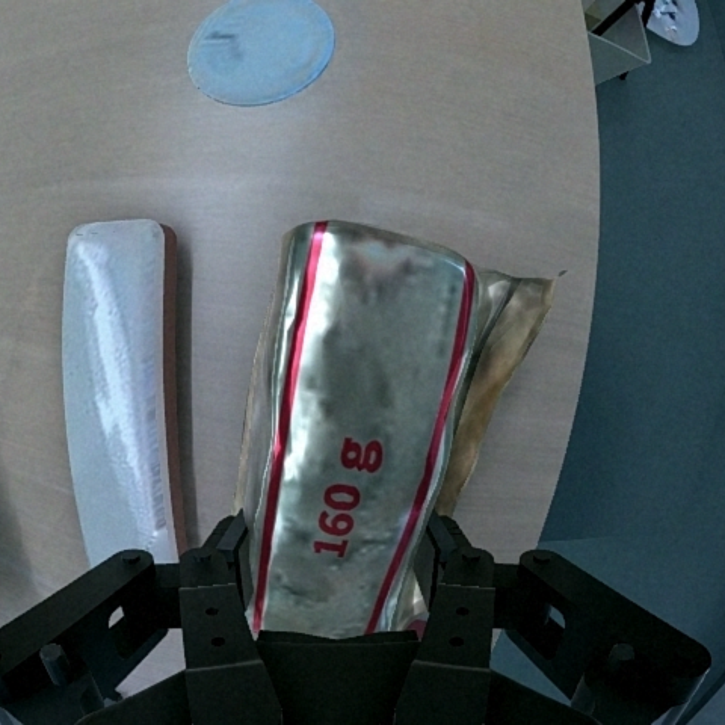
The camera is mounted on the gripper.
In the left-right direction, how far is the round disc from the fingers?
The lateral move that lines the hand up with the round disc is 4.6 cm left.
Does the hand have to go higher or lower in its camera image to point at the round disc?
To point right at the round disc, the image-frame shift for the gripper is up.
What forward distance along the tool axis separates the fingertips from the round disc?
Moving straight along its axis, the tool tip reaches the level of the round disc after 1.5 cm.
